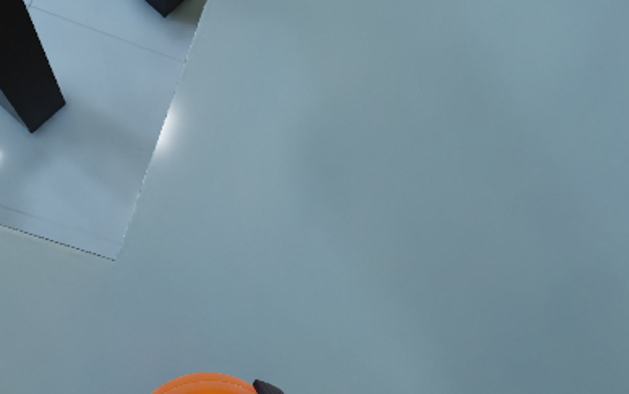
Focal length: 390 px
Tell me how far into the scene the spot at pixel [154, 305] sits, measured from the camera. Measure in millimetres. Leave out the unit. 231
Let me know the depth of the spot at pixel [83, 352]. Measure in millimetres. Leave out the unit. 205
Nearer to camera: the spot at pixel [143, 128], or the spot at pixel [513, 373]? spot at pixel [513, 373]
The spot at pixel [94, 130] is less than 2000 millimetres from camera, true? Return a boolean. True
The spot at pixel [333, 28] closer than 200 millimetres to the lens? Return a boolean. False
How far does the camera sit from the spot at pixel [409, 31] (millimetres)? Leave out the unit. 372
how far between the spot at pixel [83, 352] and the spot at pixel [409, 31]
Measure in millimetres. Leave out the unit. 353
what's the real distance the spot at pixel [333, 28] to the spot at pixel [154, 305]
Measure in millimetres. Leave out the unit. 258
